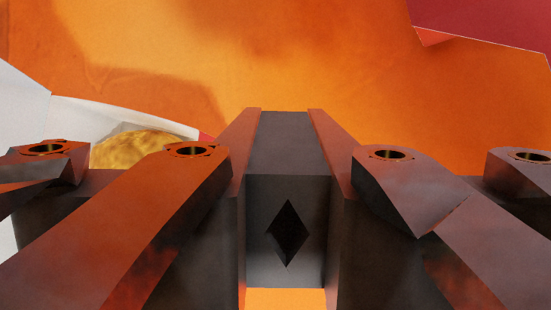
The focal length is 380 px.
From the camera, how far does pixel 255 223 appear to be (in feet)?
0.20

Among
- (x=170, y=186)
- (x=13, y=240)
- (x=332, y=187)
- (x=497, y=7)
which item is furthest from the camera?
(x=13, y=240)

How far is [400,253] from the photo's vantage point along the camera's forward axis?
1.92 inches

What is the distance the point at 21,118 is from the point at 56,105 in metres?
0.02

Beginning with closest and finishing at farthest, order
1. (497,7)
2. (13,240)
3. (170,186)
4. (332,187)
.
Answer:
(170,186) → (332,187) → (497,7) → (13,240)

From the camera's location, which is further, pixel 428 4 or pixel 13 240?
pixel 13 240

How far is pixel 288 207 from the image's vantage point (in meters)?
0.09

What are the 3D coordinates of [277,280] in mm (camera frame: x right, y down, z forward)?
(0, 22, 65)

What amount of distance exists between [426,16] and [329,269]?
13.1cm

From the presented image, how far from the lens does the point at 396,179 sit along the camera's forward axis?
1.62 inches

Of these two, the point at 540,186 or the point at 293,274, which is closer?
the point at 540,186

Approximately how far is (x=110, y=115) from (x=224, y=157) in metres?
0.24

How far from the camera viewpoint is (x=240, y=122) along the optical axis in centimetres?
9.1

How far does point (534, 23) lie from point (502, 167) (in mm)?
124

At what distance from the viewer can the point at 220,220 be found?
48 mm

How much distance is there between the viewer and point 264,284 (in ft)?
0.21

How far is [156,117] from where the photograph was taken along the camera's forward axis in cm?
20.4

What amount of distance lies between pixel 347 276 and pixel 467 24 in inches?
5.37

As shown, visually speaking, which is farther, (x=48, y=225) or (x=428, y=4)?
(x=428, y=4)

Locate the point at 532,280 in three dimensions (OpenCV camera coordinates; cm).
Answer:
(1.7, 0.8, 2.4)

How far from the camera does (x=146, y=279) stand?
0.03m

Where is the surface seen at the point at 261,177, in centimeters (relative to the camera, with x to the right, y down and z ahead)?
(-0.2, 0.4, 6.0)

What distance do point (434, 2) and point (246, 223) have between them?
13.6 cm
